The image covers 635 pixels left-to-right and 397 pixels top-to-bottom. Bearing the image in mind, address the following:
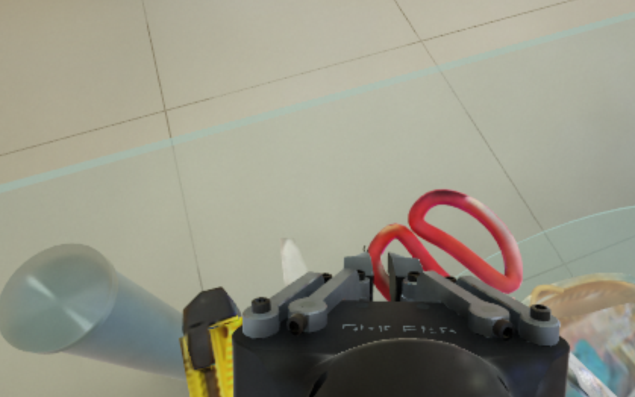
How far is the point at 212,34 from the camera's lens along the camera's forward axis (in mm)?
999

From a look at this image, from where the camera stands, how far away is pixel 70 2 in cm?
107.7

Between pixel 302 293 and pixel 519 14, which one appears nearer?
pixel 302 293

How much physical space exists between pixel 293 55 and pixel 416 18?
1.025ft

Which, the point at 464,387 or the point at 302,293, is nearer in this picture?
the point at 464,387

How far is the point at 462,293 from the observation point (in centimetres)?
13.0

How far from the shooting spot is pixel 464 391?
0.237 ft

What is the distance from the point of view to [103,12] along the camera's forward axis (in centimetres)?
105.2

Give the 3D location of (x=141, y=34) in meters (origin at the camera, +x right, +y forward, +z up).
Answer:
(-0.407, 1.011, 0.386)

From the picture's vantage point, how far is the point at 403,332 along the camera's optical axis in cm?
11.9

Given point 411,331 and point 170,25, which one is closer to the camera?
point 411,331

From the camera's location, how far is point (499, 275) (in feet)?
0.694

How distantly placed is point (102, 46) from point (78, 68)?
0.257 ft

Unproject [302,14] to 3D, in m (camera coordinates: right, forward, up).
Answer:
(-0.033, 1.015, 0.447)

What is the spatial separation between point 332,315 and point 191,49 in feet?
3.192

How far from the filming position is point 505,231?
0.726 feet

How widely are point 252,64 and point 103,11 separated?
41.8 cm
